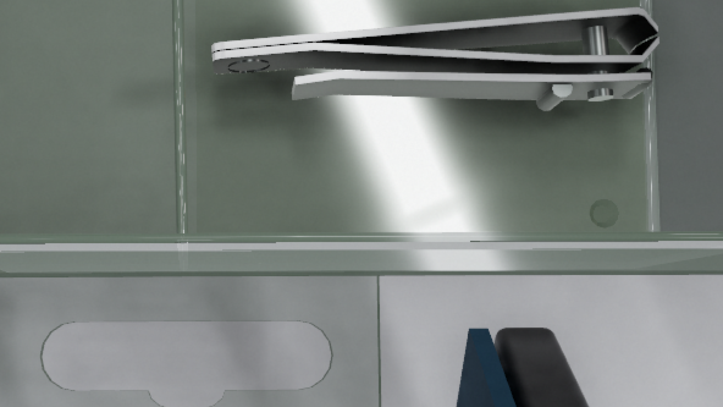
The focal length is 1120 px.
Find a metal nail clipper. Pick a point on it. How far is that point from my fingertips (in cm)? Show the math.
Where the fingertips would meet: pixel (206, 401), depth ~ 12.1 cm
Metal nail clipper: pixel (385, 49), depth ~ 14.2 cm
Ahead = object depth - fingertip depth = 14.2 - 12.1 = 2.1 cm
Right of the fingertips ~ 2.3 cm
Down from the fingertips ~ -4.2 cm
Straight-line distance = sqrt(ahead**2 + right**2 + down**2) = sqrt(2.1**2 + 2.3**2 + (-4.2)**2) = 5.2 cm
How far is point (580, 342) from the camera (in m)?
0.152
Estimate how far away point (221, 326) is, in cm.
15.2
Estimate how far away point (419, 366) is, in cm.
15.2
